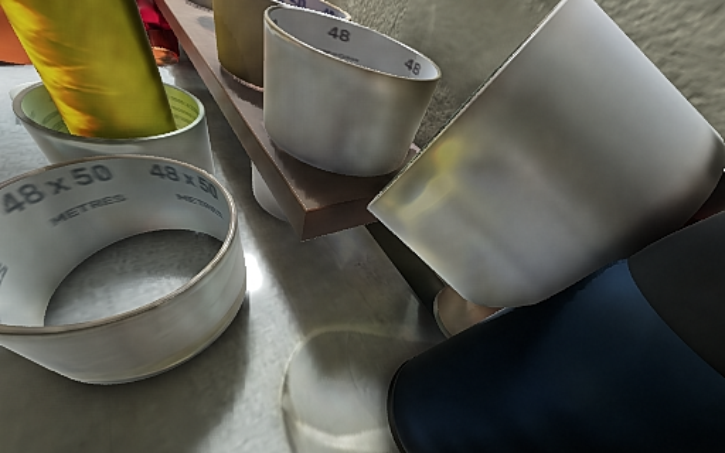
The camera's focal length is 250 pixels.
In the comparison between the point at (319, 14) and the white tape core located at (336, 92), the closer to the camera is the white tape core located at (336, 92).
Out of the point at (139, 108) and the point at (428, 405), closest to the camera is the point at (428, 405).
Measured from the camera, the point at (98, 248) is 13.0 cm away.
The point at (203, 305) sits 9.5 cm from the camera.
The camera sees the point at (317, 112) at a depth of 10.0 cm.
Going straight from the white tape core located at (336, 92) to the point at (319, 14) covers 7.4 cm.
